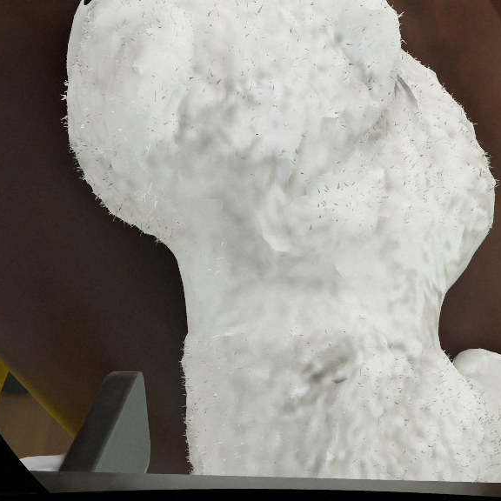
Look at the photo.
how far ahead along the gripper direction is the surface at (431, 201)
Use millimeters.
Something like 24 mm.
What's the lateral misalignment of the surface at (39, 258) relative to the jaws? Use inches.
3.5 in left, approximately.
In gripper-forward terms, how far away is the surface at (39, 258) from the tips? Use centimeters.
The surface at (39, 258) is 6.0 cm ahead.
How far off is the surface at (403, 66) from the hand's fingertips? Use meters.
I estimate 0.082 m.
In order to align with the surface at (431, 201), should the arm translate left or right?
That's right.
